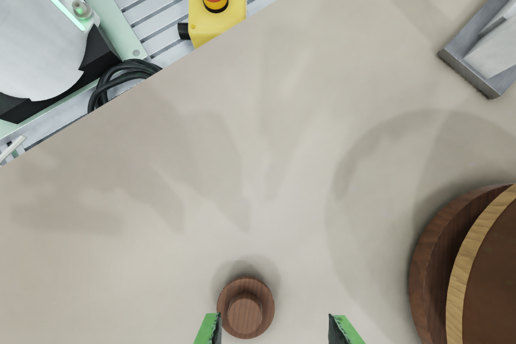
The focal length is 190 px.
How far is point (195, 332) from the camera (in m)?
0.135
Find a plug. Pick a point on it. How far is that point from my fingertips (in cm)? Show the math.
Where the fingertips would meet: pixel (272, 339), depth ~ 7.8 cm
Plug: pixel (238, 312), depth ~ 11.7 cm
Ahead = object depth - fingertip depth = 11.7 - 7.8 = 3.9 cm
Right of the fingertips ~ -1.8 cm
Down from the fingertips ~ 1.5 cm
Total distance = sqrt(ahead**2 + right**2 + down**2) = sqrt(3.9**2 + (-1.8)**2 + 1.5**2) = 4.5 cm
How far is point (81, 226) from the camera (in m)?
0.142
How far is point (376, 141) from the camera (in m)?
0.146
